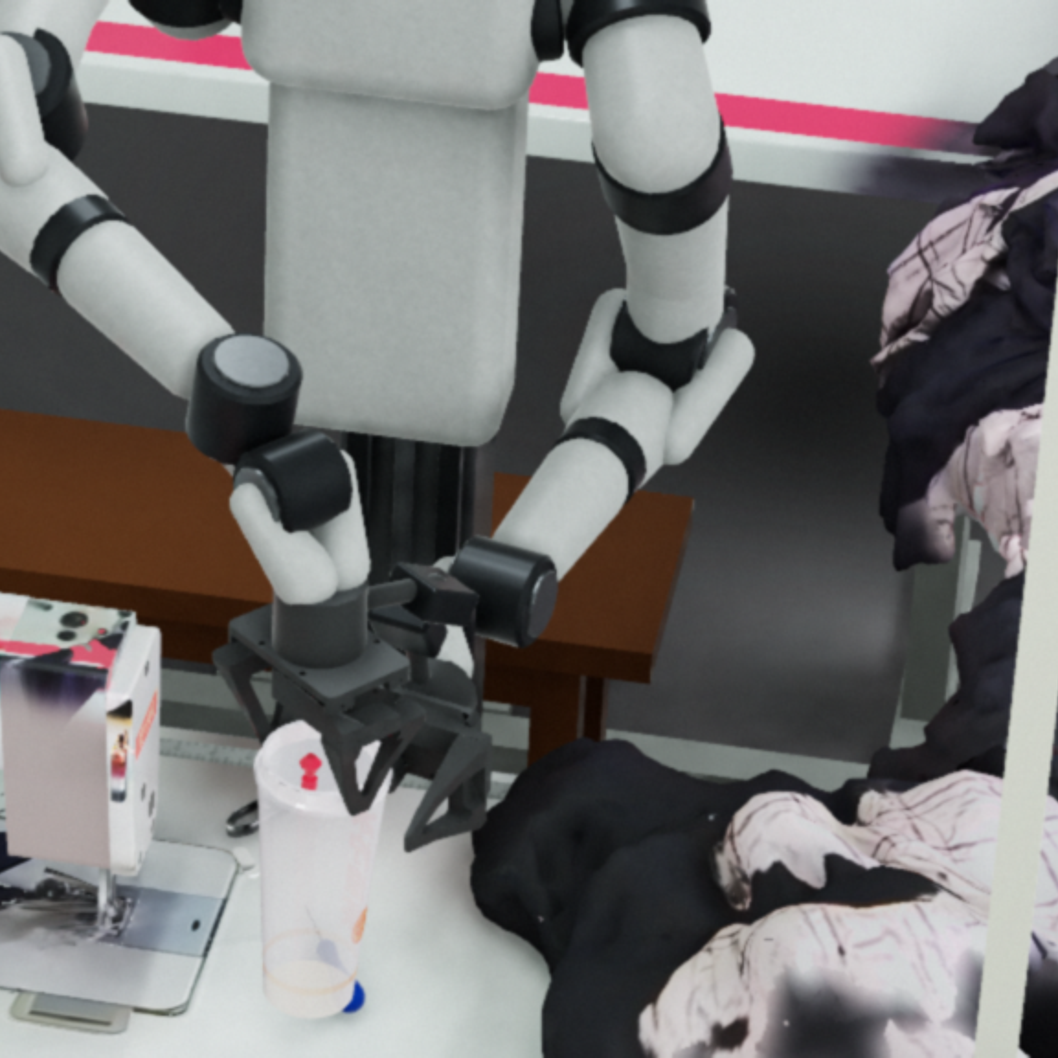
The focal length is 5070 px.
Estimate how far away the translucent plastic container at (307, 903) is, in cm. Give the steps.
True size ≈ 6.6 cm
Edge pixels: (260, 900), (367, 908)
Size in pixels = sqrt((367 - 260)^2 + (908 - 900)^2) = 107 px
Distance from the camera = focal length * true size / size in pixels = 5070 * 6.6 / 107 = 312.7 cm
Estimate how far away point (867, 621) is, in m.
4.964
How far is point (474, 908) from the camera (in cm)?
334.4
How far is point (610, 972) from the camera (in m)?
3.173
